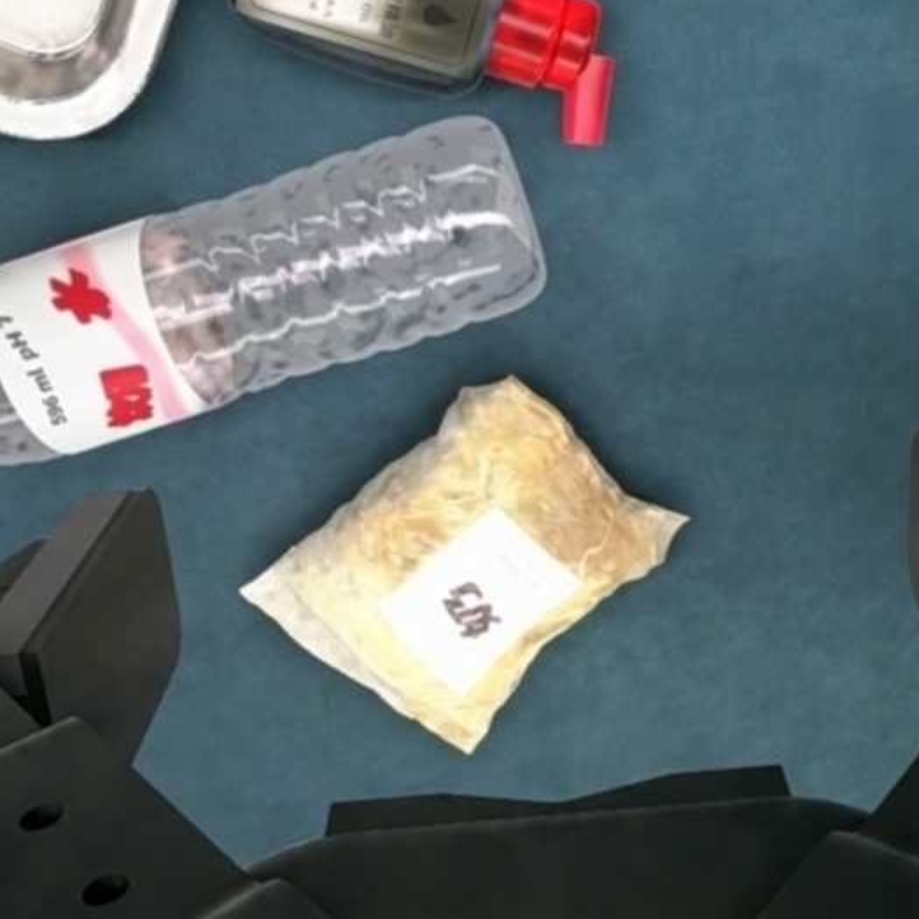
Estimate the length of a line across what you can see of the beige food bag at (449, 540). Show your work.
Physical size: about 8.3 cm
Opposite edges: (381, 472), (549, 640)
Size in the image = sqrt((549 - 381)^2 + (640 - 472)^2) = 238 px
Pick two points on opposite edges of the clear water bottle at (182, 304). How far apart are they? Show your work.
Physical size: about 6.0 cm
Opposite edges: (154, 215), (216, 407)
Size in the image = sqrt((216 - 154)^2 + (407 - 215)^2) = 202 px
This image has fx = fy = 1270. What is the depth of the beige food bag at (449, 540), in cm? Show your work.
Depth = focal length * physical size / size in the image = 1270 * 8.3 / 238 = 44.3 cm
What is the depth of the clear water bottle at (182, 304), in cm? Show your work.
Depth = focal length * physical size / size in the image = 1270 * 6.0 / 202 = 37.7 cm
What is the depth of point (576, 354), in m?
0.437
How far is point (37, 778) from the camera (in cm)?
8.0
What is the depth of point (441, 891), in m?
0.077
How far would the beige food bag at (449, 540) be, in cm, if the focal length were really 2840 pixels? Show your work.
Depth = focal length * physical size / size in the image = 2840 * 8.3 / 238 = 99.0 cm
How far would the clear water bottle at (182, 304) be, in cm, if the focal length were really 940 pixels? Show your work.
Depth = focal length * physical size / size in the image = 940 * 6.0 / 202 = 27.9 cm
